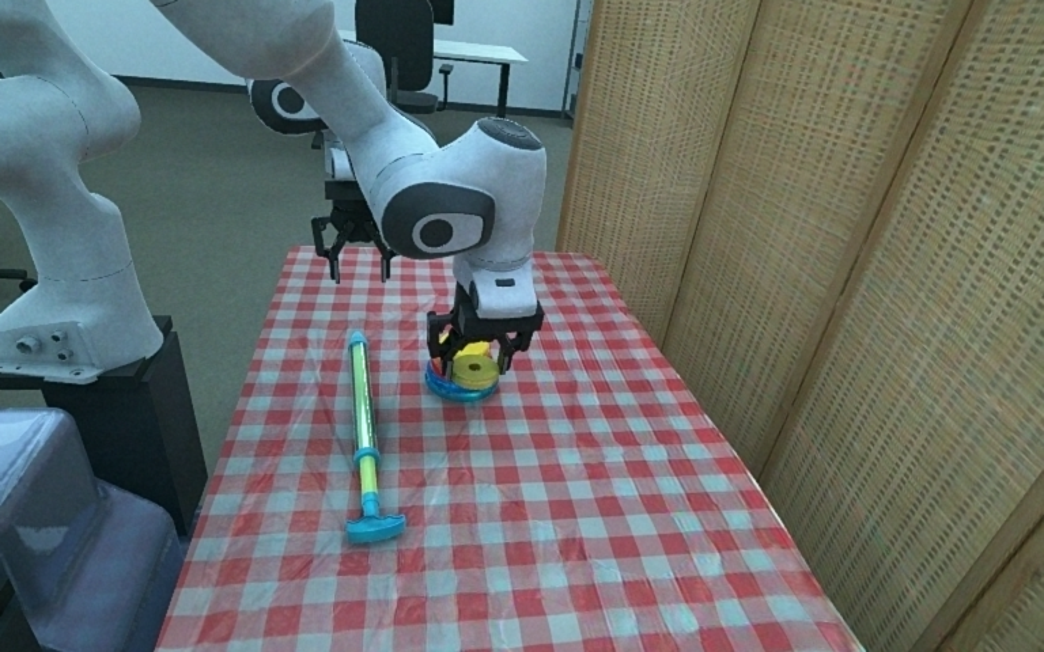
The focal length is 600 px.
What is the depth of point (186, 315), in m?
2.305
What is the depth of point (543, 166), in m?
0.593
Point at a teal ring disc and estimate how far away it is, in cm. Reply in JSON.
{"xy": [479, 393], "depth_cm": 91.1}
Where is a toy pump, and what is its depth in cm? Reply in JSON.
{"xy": [369, 459], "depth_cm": 75.4}
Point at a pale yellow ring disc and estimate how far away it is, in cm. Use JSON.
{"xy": [480, 372], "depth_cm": 79.3}
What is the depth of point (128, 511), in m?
0.878
